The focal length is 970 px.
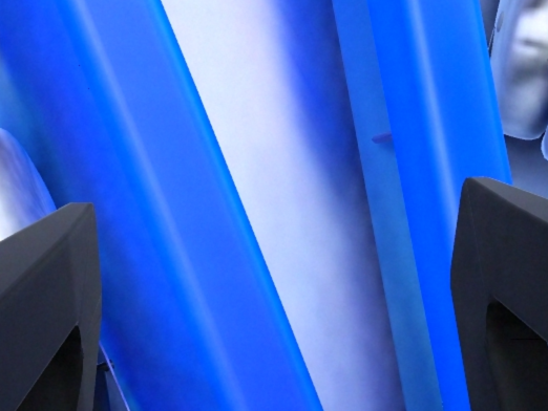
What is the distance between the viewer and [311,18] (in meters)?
0.268

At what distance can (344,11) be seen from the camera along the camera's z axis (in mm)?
259

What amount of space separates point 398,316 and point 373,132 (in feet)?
0.165

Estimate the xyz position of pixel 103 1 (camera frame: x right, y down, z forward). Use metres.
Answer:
(-0.029, -0.035, 0.161)

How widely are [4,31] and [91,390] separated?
11.5cm

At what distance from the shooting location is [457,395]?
19.1 cm

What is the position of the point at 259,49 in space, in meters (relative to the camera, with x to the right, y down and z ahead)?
(-0.004, -0.043, 0.263)

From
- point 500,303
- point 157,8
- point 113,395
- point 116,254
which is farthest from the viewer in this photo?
point 113,395

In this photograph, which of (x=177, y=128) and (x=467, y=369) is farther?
(x=177, y=128)

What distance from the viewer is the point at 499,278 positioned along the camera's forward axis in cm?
9.1

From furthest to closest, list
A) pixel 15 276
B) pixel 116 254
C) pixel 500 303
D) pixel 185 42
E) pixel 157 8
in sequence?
pixel 185 42 > pixel 116 254 > pixel 157 8 > pixel 500 303 > pixel 15 276

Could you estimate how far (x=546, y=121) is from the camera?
0.814 ft

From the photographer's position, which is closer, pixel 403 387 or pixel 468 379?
pixel 468 379

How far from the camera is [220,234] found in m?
0.167

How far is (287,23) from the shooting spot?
0.266m

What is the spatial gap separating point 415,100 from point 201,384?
0.066 metres

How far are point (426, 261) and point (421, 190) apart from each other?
1.4 cm

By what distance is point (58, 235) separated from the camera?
0.087 metres

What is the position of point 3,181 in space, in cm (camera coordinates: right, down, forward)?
(-5.1, -0.4, 18.2)

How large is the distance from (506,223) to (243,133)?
17.6 centimetres

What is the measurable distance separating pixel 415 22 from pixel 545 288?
10.9 centimetres

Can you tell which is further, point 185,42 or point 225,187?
point 185,42

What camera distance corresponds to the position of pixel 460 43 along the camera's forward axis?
7.21 inches
